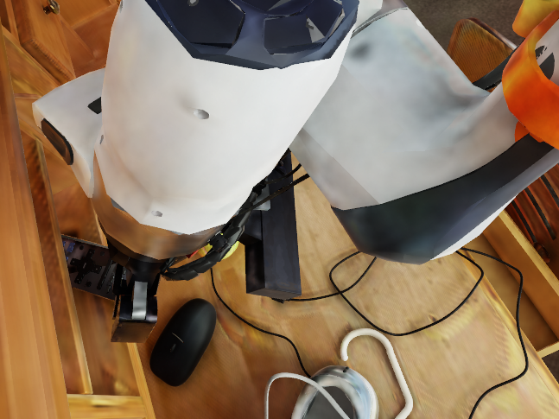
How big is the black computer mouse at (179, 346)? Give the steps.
Physical size ≈ 10.9 cm
Edges: (161, 379), (207, 300)
Apparent size = √((207 - 161)² + (379 - 300)²) = 91 px
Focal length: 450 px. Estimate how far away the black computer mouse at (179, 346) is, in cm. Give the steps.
Distance = focal length × physical size / apparent size = 450 × 10.9 / 91 = 53.9 cm
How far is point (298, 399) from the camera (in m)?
0.44
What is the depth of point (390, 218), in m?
0.21
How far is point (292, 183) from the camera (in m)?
0.29
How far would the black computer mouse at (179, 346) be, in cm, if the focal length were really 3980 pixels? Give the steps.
Distance = focal length × physical size / apparent size = 3980 × 10.9 / 91 = 476.7 cm
